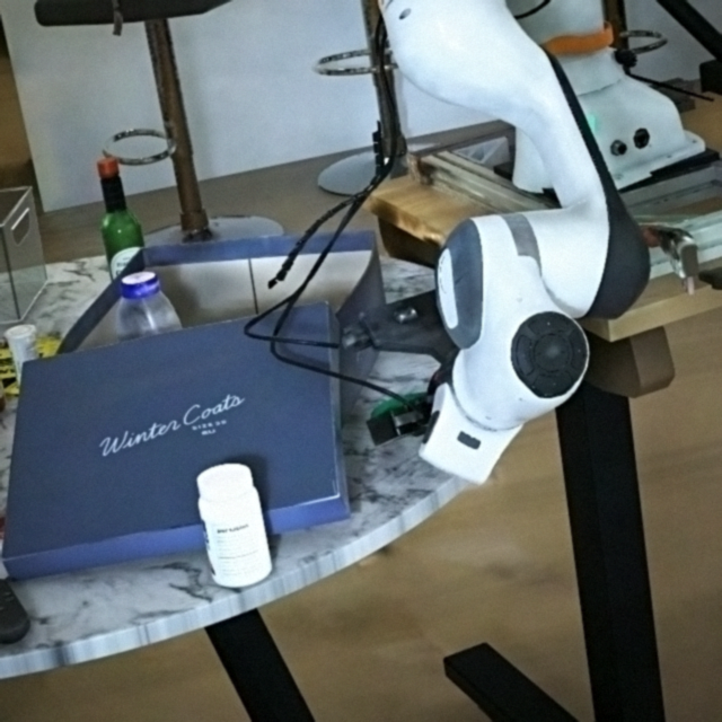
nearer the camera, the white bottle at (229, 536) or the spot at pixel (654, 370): white bottle at (229, 536)
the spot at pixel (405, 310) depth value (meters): 1.93
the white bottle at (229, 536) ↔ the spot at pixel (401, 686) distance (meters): 1.34
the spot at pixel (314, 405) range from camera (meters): 1.96
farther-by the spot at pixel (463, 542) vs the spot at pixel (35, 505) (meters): 1.57
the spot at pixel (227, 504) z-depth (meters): 1.82
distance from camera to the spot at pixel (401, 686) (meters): 3.12
